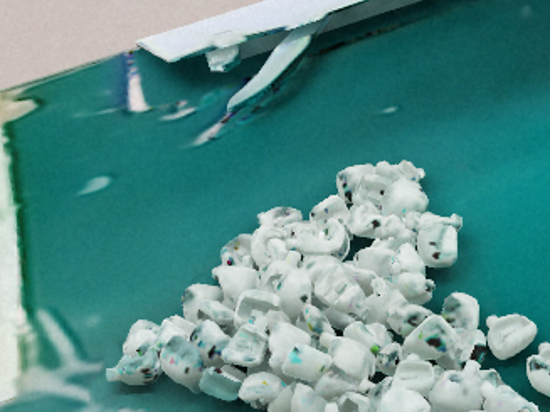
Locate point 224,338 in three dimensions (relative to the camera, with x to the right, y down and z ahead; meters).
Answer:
(-0.013, 0.034, 0.429)

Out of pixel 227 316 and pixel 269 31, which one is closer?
pixel 227 316

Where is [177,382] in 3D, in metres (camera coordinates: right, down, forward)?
(-0.025, 0.046, 0.435)

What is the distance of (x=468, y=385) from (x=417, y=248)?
2.52 inches

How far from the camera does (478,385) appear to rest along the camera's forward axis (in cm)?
39.5

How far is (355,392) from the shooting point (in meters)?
0.414

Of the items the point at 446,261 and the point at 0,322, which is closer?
the point at 446,261

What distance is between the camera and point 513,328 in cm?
41.9

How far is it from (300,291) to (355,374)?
0.031 m

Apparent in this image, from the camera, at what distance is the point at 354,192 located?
1.547 ft

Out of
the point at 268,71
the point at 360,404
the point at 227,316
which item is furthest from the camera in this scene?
the point at 268,71

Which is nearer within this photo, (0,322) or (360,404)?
(360,404)

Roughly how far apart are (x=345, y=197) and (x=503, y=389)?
10.2cm

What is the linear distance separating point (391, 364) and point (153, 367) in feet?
0.212

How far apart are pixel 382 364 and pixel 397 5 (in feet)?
0.578

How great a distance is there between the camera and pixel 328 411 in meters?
0.404

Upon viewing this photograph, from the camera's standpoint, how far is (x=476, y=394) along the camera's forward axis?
15.54 inches

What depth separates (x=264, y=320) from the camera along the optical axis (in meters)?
0.428

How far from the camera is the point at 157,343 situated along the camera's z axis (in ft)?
1.435

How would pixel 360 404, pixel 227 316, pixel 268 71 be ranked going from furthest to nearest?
pixel 268 71
pixel 227 316
pixel 360 404

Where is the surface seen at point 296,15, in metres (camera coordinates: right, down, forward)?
(0.007, -0.061, 0.544)

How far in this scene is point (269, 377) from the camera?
419 millimetres

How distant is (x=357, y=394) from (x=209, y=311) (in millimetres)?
50
